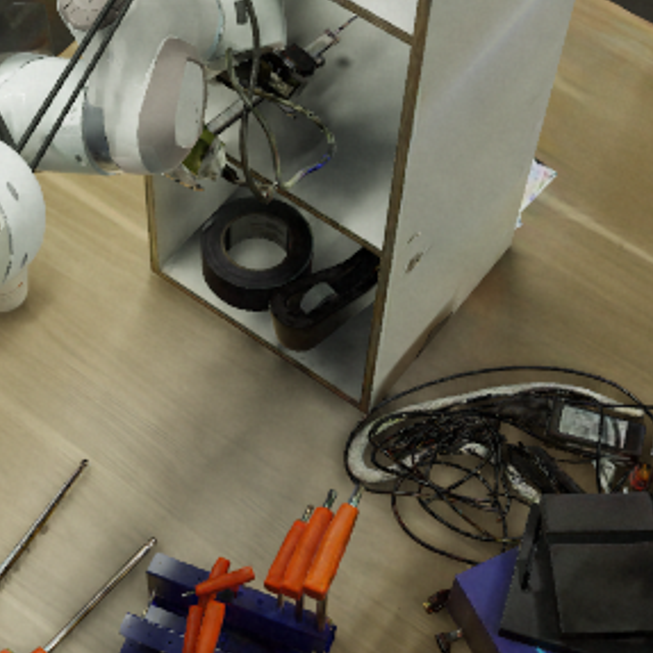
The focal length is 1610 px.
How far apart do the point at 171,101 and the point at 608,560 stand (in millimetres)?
647

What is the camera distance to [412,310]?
1.693m

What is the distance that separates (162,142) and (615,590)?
25.21 inches

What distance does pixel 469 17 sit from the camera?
1.317 meters

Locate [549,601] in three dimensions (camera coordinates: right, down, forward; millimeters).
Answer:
(217, 268, 1571)

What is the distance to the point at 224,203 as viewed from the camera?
1903 millimetres

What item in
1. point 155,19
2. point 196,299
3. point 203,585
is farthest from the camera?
point 196,299

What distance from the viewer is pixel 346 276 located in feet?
5.903

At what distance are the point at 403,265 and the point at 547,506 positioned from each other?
0.281m

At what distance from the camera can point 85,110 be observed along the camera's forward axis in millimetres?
1276

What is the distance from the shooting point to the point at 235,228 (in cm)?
184.6

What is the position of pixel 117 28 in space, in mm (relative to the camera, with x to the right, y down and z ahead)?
(-160, -228, 1224)

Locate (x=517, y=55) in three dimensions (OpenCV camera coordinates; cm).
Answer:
(17.8, -25.2, 149.8)

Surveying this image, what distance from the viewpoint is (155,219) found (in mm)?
1769

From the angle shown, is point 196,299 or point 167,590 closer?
point 167,590

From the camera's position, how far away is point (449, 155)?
1.490 m

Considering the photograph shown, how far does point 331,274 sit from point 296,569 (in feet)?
1.486

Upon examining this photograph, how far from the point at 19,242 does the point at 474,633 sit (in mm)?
730

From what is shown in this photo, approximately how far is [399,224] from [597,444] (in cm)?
38.2

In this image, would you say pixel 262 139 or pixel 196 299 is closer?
pixel 262 139

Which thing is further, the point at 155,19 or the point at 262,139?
the point at 262,139

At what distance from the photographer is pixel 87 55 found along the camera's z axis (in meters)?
1.256

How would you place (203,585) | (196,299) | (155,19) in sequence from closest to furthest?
(155,19), (203,585), (196,299)
